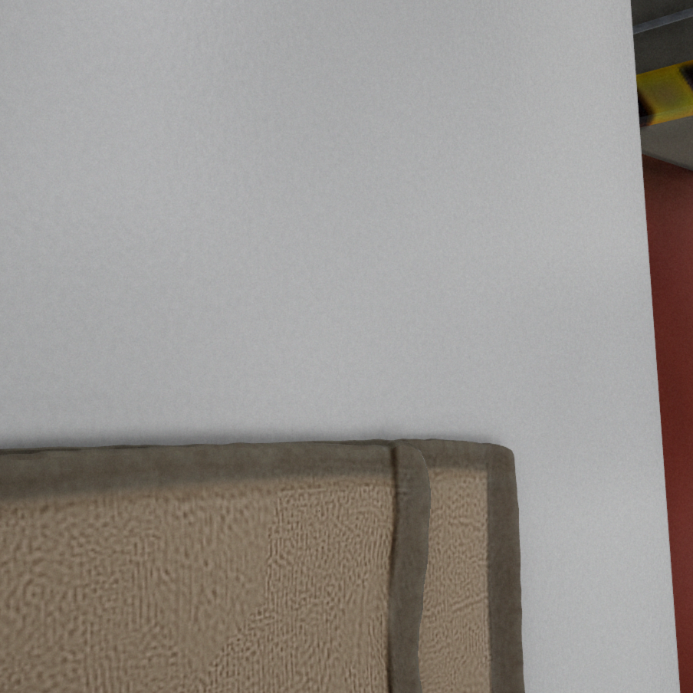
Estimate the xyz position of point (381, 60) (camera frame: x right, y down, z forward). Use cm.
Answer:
(1.2, -9.6, 35.3)

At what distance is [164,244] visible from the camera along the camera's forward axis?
0.28m

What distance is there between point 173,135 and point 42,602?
126mm

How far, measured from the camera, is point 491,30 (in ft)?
1.34

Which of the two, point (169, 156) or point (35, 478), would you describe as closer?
point (35, 478)

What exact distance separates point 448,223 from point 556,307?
0.08 metres

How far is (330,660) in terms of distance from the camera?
0.978 ft

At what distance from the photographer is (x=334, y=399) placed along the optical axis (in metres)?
0.32

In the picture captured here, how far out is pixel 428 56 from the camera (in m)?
0.37

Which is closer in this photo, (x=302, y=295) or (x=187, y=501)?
(x=187, y=501)

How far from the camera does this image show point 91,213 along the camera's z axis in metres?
0.26

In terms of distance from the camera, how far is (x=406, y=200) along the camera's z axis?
358 millimetres

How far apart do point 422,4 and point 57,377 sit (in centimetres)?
20.5

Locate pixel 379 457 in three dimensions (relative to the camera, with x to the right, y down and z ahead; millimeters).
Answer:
(10, 35, 324)

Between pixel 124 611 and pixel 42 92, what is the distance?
125mm

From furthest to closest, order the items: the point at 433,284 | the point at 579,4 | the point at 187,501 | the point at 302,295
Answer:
the point at 579,4 → the point at 433,284 → the point at 302,295 → the point at 187,501

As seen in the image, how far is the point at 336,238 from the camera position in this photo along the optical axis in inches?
12.92

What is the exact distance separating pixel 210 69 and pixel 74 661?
161 millimetres

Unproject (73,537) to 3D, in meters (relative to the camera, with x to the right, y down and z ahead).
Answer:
(-0.062, 0.044, 0.236)

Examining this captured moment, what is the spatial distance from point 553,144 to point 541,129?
10 millimetres

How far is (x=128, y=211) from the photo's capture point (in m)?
0.27

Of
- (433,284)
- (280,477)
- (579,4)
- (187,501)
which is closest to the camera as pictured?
(187,501)

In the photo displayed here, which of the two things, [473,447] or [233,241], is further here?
[473,447]
